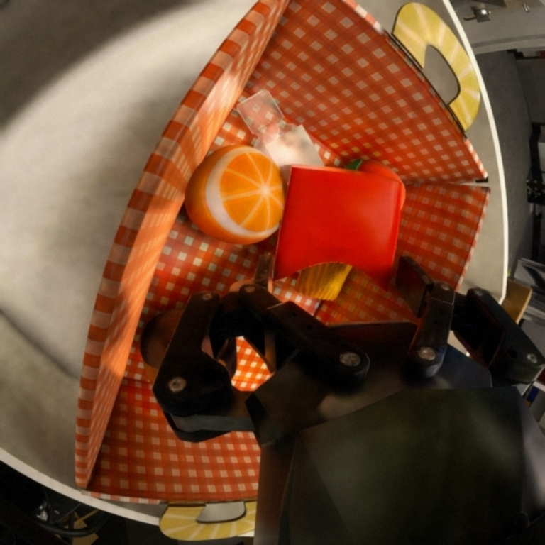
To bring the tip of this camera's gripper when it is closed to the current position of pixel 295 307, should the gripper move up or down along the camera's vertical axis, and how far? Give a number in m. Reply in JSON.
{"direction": "down", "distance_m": 0.019}

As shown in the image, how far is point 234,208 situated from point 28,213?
0.448 ft

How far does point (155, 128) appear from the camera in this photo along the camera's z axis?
0.139 meters

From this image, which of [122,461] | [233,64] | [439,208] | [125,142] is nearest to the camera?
[233,64]

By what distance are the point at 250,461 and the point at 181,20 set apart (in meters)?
0.307

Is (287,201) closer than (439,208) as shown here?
Yes

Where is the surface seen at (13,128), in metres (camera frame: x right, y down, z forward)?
(-0.163, -0.091, 0.094)

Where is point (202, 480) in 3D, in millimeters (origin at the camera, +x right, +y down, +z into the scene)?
(-42, 126, 125)

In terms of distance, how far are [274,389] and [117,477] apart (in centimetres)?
11.8

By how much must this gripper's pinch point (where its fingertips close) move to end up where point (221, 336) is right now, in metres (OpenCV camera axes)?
(-0.062, 0.035, -0.053)

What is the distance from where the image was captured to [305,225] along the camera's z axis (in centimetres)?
14.0

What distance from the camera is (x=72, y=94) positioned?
0.107m

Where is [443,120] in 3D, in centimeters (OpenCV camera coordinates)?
(9.4, -8.4, 11.0)

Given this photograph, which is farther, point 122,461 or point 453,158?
point 453,158

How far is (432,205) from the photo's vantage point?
6.58 inches

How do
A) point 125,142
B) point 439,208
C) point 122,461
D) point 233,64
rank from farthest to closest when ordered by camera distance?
point 439,208
point 125,142
point 122,461
point 233,64

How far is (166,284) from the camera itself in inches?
6.32

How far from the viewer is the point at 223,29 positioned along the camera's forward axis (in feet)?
0.427

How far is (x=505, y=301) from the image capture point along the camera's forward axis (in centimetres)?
24.0

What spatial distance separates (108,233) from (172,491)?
0.523ft

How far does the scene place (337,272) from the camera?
19.1cm

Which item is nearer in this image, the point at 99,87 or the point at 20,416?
the point at 20,416

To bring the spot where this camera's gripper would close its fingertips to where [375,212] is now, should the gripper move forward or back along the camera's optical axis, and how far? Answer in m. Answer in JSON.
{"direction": "back", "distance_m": 0.035}

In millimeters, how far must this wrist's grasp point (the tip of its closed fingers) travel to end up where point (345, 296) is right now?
47

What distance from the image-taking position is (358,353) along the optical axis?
0.074m

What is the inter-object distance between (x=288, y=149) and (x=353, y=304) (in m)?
0.121

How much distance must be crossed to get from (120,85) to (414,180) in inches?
8.48
